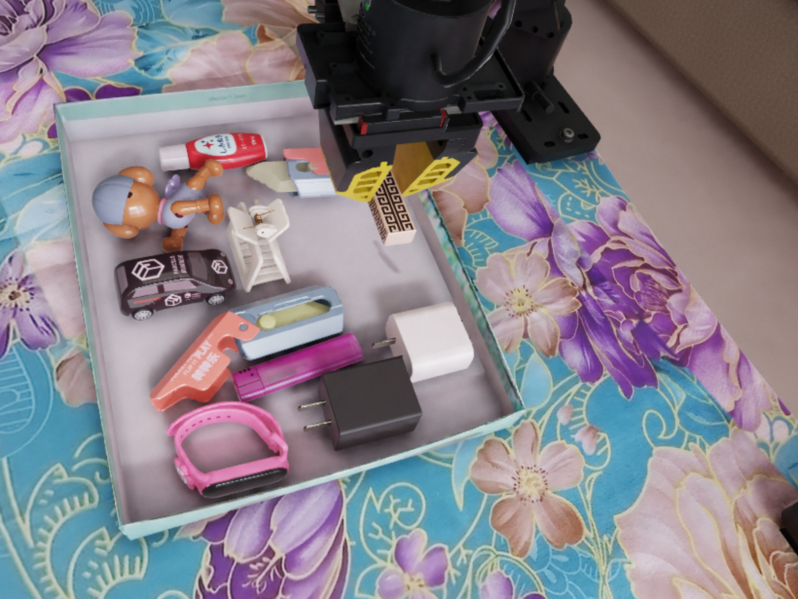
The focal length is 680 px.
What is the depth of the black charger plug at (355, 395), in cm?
39.6
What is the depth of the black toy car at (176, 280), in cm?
40.6
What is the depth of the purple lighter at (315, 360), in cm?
41.7
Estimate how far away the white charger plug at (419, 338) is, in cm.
42.7
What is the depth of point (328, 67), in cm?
32.9
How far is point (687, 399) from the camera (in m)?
0.474
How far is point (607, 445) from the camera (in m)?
0.442
